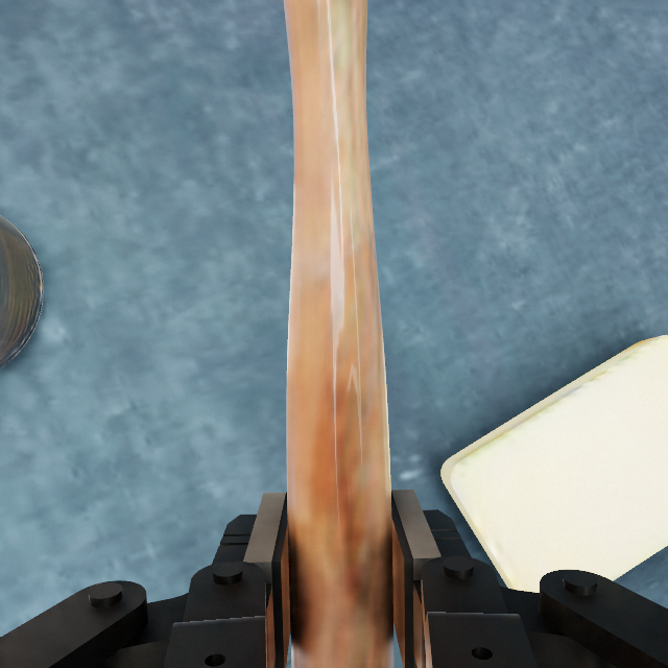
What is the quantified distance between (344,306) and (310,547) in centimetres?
4.5

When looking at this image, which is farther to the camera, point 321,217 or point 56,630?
point 321,217

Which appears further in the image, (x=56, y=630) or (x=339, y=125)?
(x=339, y=125)

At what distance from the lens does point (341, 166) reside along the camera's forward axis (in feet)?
0.42

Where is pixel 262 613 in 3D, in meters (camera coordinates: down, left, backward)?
(0.041, 0.011, -0.101)

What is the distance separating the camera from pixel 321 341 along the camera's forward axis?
0.13m

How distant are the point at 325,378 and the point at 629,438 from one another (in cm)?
19.1

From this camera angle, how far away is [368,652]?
0.410ft

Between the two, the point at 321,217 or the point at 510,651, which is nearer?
the point at 510,651

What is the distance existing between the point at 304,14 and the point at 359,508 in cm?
9.3

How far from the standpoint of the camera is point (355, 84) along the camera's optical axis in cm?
13.0

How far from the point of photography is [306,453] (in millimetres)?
128

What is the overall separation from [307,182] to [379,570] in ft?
0.24

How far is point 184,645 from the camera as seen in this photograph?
0.08 m

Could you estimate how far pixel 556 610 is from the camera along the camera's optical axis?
102mm

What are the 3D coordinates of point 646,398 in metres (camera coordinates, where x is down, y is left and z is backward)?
(0.026, -0.125, -0.274)

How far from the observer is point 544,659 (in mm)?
103

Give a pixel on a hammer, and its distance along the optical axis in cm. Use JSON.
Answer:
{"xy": [328, 159], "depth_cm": 12.7}
